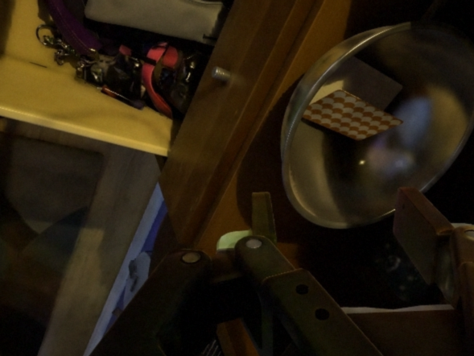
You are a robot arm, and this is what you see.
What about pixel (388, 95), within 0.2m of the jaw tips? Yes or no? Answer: no
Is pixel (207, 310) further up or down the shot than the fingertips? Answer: down
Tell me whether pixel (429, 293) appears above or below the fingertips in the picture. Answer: below
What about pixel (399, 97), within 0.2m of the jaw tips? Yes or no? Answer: no
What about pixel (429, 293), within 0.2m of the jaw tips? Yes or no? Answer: no
